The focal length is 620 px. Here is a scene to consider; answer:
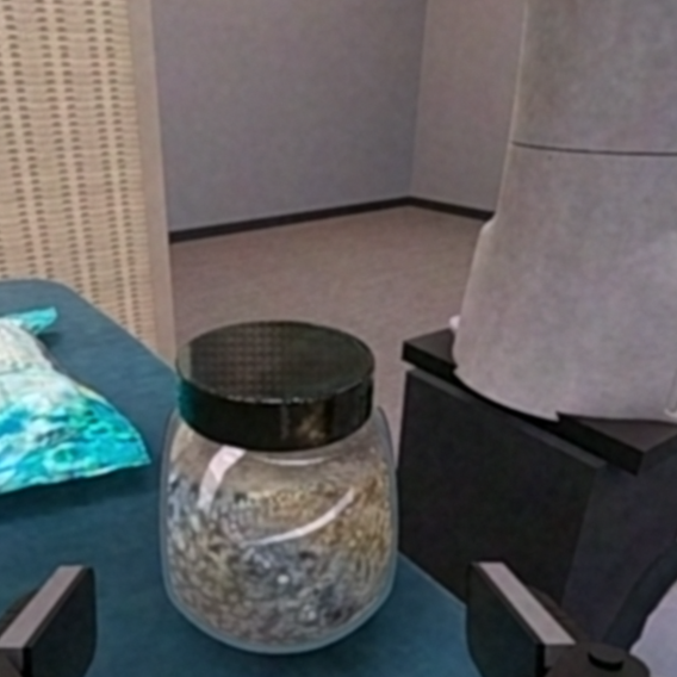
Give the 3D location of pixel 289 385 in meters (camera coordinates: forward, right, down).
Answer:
(0.181, -0.016, 0.015)

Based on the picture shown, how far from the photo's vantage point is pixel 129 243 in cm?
97.3

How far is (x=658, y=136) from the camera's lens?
12.40 inches

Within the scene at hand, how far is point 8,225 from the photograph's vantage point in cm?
85.2

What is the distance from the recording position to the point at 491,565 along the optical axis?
0.139 m

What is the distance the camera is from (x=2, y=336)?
34.7 centimetres

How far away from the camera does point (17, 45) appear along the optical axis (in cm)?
79.4

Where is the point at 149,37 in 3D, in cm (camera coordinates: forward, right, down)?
(89.5, -28.1, -43.2)

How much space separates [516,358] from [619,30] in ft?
0.542

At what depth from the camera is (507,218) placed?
1.216ft

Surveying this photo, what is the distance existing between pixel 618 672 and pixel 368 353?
12.1 centimetres

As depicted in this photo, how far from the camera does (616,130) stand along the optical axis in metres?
0.317

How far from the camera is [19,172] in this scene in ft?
2.756

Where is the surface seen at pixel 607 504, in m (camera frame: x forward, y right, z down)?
(0.359, 0.146, 0.094)

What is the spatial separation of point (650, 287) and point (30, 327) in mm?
386

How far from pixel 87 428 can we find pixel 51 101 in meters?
0.720

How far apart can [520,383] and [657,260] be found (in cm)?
9.2
